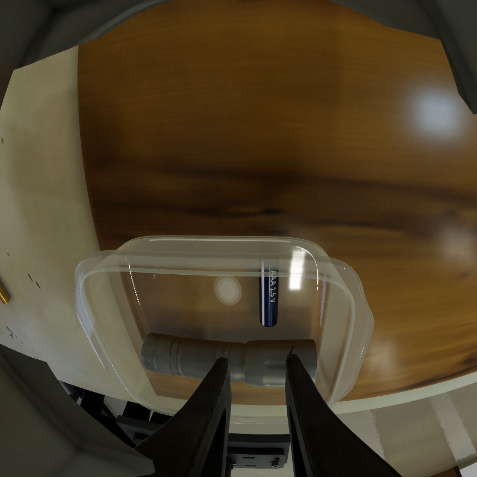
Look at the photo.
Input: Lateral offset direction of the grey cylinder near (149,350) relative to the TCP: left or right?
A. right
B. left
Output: B
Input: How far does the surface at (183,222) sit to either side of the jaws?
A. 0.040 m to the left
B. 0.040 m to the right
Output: A
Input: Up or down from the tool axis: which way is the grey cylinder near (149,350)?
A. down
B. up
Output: A
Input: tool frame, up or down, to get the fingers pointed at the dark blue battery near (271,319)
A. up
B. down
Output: B
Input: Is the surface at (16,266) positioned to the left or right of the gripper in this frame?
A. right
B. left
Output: B
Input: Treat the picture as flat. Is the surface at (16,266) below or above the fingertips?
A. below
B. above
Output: B
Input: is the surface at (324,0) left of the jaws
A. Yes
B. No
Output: B
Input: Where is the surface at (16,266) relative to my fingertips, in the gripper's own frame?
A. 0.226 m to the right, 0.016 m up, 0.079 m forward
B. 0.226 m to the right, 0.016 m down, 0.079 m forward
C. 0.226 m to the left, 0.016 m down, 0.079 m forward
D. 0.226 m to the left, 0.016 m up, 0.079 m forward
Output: C
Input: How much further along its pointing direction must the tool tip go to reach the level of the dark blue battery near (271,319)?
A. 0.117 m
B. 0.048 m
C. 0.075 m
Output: B
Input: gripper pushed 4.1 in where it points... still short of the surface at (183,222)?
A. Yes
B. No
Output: B
